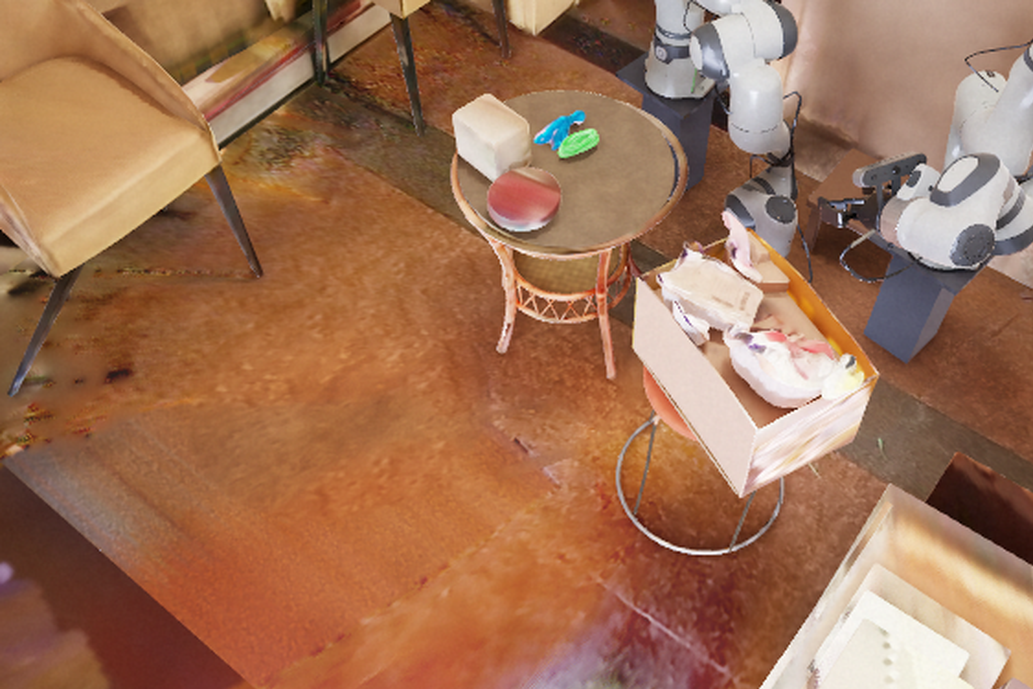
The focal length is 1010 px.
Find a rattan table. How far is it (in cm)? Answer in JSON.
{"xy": [611, 197], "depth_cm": 205.6}
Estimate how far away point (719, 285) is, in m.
1.768
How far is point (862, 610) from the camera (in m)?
1.312
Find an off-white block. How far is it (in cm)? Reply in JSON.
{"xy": [475, 124], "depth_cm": 199.2}
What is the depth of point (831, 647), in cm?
128.6
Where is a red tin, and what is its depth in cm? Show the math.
Location: (532, 201)
Endpoints: (487, 199), (560, 199)
Apparent span = 560 - 487 = 73 px
Actual span: about 14.4 cm
Distance from the camera = focal length * actual span / apparent span = 1010 * 14.4 / 73 = 199.2 cm
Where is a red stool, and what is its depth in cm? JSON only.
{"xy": [668, 408], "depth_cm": 188.2}
